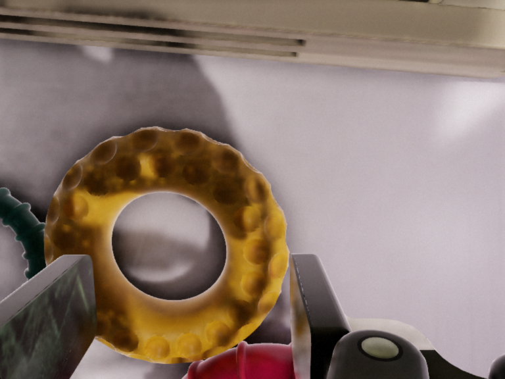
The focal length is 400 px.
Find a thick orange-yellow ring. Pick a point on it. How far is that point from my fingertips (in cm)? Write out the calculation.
Where the fingertips would meet: at (195, 289), depth ~ 10.1 cm
Thick orange-yellow ring: at (223, 174), depth ~ 12.9 cm
Forward = object depth - fingertip depth = 12.9 - 10.1 = 2.8 cm
Right of the fingertips ~ 0.5 cm
Down from the fingertips ~ -3.0 cm
Distance = sqrt(forward**2 + right**2 + down**2) = sqrt(2.8**2 + 0.5**2 + (-3.0)**2) = 4.1 cm
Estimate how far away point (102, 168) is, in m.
0.13
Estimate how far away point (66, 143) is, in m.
0.15
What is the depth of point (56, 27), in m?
0.11
